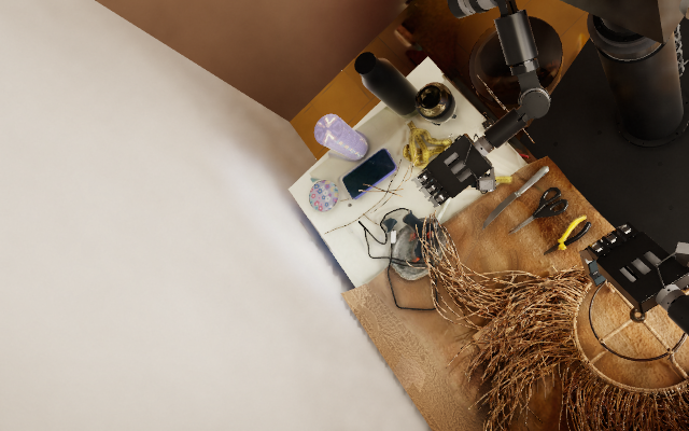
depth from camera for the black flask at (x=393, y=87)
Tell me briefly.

About 1.81 m from the camera.

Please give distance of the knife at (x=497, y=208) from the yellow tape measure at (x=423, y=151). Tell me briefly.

0.27 m

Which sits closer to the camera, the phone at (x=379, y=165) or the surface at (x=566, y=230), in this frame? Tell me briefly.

The surface at (x=566, y=230), by the look of it.

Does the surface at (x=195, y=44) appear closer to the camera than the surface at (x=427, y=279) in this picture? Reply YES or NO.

NO.

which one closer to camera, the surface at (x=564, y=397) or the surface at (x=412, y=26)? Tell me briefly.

I'd say the surface at (x=564, y=397).

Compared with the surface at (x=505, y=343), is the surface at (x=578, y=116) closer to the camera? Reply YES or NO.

NO.

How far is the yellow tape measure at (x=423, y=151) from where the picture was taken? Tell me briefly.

Roughly 1.93 m.

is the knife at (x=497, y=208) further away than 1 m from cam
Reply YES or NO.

YES.

